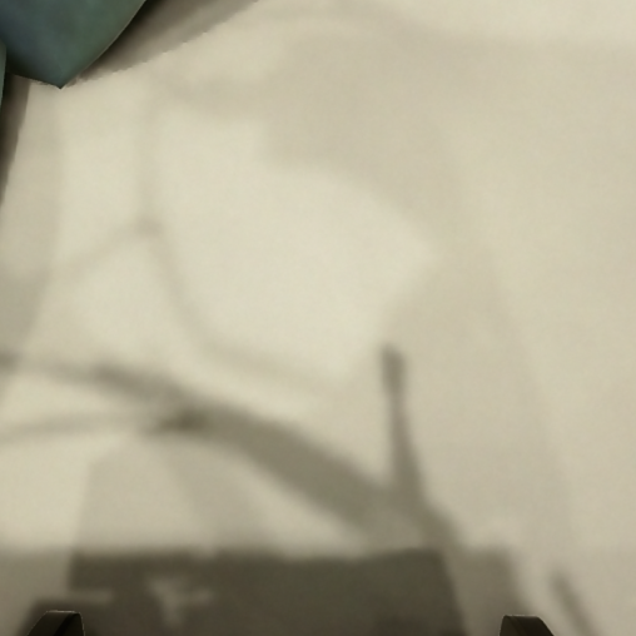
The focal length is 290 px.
What's the distance from my viewpoint to point (229, 227)? In cm, please.
The depth is 8.7 centimetres.
Which of point (565, 571) and point (373, 114) is the camera farther from?
Point (373, 114) is the farther one.
Taking depth into account, what's the distance between point (115, 199) and point (373, 237)? In cm, please.
I get 7.9 centimetres.
Quick sanity check: point (76, 217) more than 4 centimetres out from the camera?
yes
